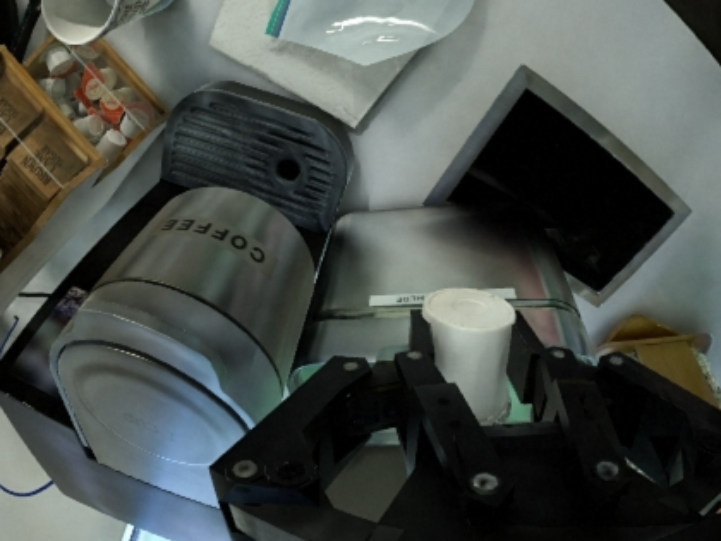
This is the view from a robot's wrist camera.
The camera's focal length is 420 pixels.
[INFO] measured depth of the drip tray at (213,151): 16 inches
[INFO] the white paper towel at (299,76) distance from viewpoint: 15 inches
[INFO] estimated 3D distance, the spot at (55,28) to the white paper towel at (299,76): 9 inches
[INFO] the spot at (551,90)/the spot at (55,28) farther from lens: the spot at (551,90)
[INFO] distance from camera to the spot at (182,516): 11 inches
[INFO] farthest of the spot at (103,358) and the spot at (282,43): the spot at (282,43)
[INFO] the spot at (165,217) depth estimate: 8 inches
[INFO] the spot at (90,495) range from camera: 12 inches
